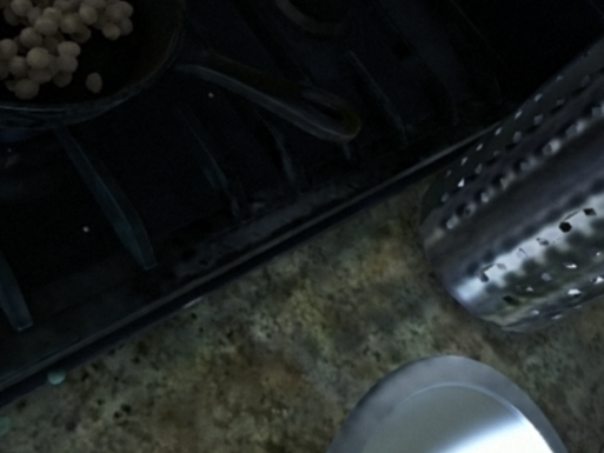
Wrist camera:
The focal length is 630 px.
The Euclidean distance from the silver utensil holder at 463,232 to the black stovetop at 120,287 measures 20 cm.
The Euclidean distance from the surface at 476,155 to the surface at 363,335 measures 12 cm.
The Euclidean distance from the surface at 500,250 to the surface at 306,32 measures 22 cm.
The Euclidean distance from the surface at 591,344 to the surface at 187,385 measures 28 cm.
